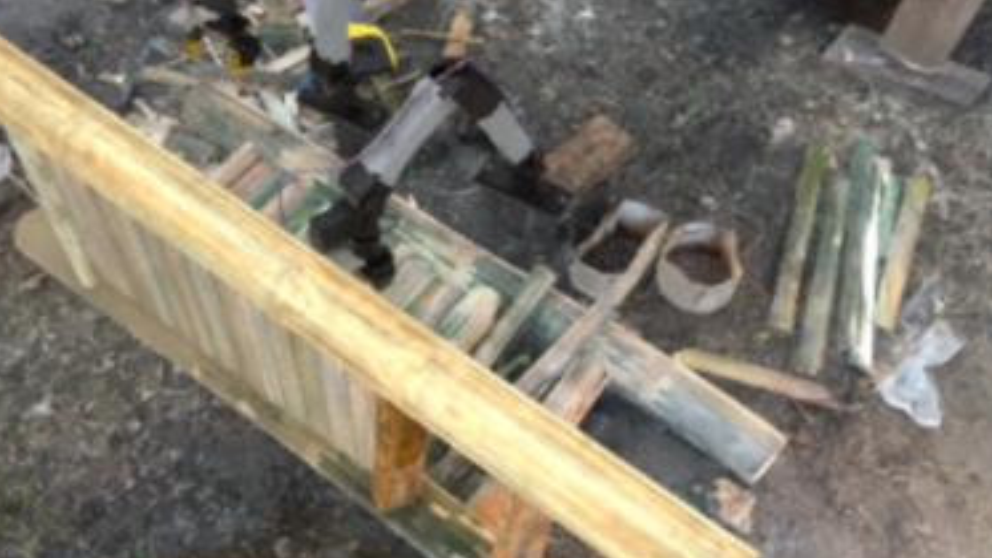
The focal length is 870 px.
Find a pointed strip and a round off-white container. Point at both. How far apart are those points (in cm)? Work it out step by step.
Pointed strip: at (690, 357), depth ≈ 180.6 cm
Round off-white container: at (711, 296), depth ≈ 178.4 cm
Offset in the image plane ≈ 13.0 cm
Depth offset = 180.6 - 178.4 = 2.2 cm
Distance = sqrt(offset in the image plane^2 + depth offset^2) = sqrt(13.0^2 + 2.2^2) = 13.2 cm
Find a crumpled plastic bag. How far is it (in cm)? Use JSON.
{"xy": [902, 386], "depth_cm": 175.0}
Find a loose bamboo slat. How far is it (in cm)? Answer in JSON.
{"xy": [817, 152], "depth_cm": 198.9}
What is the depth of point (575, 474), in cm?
102.3
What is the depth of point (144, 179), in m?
1.199
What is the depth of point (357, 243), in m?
1.566
